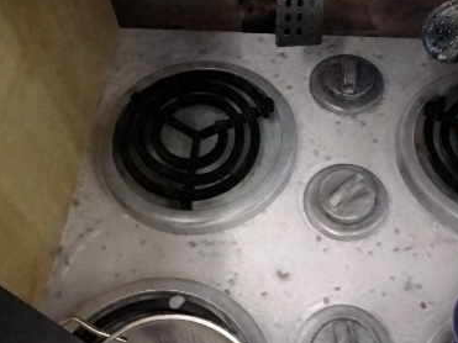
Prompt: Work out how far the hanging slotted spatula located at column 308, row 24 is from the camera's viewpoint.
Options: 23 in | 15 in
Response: 15 in

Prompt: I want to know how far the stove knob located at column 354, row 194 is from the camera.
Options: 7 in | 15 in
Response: 15 in

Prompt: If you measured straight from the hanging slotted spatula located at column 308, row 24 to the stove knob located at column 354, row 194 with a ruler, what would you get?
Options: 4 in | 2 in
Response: 4 in

